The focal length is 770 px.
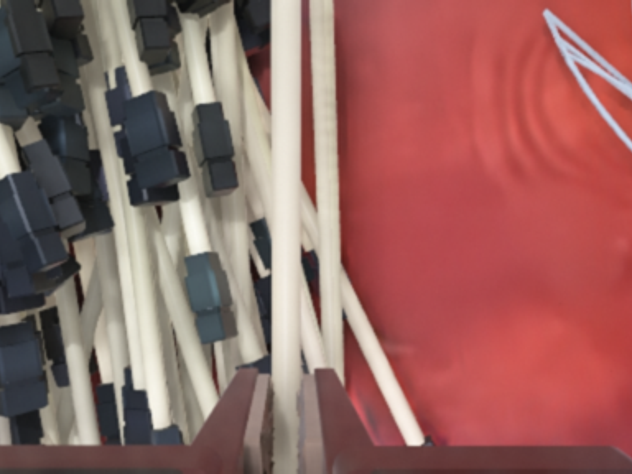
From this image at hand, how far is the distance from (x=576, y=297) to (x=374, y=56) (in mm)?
88

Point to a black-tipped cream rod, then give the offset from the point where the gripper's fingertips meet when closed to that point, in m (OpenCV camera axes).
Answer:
(22, 23), offset (-0.056, -0.079, 0.027)

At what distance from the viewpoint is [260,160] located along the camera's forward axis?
20.0 cm

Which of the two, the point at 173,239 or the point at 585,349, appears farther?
the point at 585,349

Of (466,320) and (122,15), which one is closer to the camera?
(122,15)

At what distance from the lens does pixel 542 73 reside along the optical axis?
0.218 metres

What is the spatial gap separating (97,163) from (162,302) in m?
0.038

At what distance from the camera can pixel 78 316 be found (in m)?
0.197

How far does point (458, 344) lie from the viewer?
0.721 feet

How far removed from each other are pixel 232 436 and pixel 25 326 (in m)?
0.106

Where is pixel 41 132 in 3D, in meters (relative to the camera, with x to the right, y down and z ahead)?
(-0.063, -0.024, 0.177)

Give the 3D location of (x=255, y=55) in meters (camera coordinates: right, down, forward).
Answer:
(-0.017, -0.051, 0.215)

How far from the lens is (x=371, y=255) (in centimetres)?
21.8

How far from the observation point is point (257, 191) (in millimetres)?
205

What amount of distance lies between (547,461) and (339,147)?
159 millimetres

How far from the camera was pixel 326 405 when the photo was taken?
4.27 inches

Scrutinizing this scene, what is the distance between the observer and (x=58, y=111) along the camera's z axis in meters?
0.173

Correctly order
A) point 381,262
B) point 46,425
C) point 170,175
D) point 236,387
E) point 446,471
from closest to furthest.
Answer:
point 446,471 < point 236,387 < point 170,175 < point 46,425 < point 381,262
